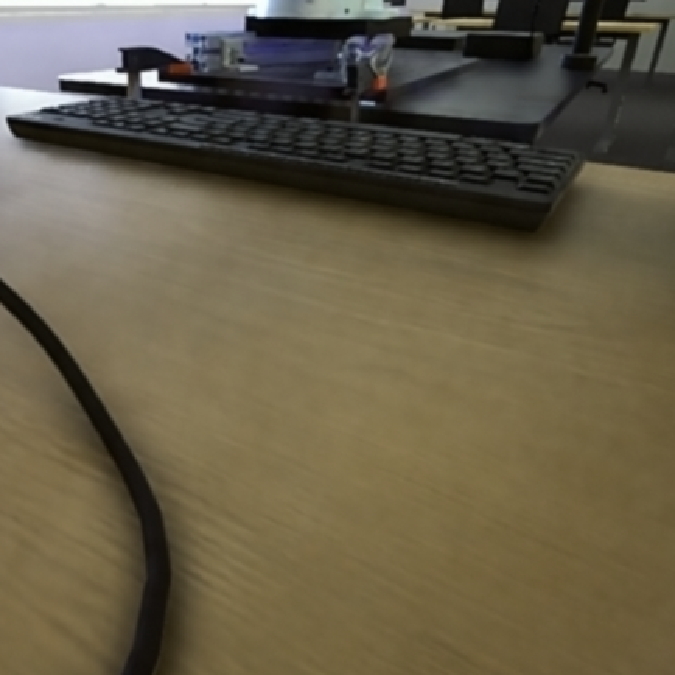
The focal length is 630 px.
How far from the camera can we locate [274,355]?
221mm

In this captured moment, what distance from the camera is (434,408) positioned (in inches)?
7.98

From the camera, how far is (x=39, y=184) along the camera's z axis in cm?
38.6

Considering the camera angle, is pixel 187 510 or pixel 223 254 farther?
pixel 223 254

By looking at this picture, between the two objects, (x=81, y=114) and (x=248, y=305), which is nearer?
(x=248, y=305)

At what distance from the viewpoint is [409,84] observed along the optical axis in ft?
2.421

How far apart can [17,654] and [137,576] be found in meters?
0.027

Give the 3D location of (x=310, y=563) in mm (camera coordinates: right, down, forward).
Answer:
(-7, 50, 144)

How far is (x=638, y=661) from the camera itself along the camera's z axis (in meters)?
0.135

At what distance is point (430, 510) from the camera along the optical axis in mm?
163

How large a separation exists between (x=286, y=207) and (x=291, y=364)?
180 mm

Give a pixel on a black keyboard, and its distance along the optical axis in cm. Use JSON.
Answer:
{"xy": [517, 192], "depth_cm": 35.8}

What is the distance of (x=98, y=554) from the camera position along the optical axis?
0.137m

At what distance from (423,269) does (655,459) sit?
136 mm

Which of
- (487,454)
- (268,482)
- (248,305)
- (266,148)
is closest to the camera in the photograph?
(268,482)

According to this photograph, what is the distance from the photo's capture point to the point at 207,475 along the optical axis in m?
0.164

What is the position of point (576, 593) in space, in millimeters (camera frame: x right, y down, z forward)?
(49, 54, 147)

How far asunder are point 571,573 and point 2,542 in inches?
5.07
